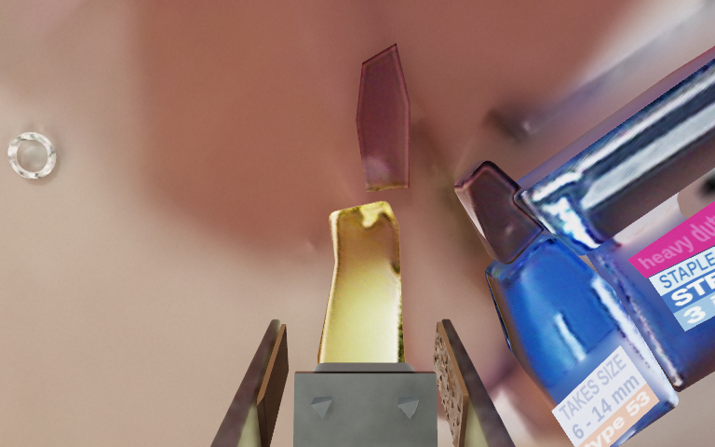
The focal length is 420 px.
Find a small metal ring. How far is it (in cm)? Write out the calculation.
Location: (19, 139)
Endpoints: (15, 171), (47, 139)
Size in pixels = sqrt((47 - 15)^2 + (171 - 139)^2) = 45 px
Physical size: about 2.2 cm
Distance = focal length * physical size / size in pixels = 420 * 2.2 / 45 = 20.5 cm
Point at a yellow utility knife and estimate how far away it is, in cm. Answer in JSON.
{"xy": [370, 332], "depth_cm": 19.3}
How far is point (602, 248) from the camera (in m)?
0.18
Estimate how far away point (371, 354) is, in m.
0.19
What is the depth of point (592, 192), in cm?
17.1
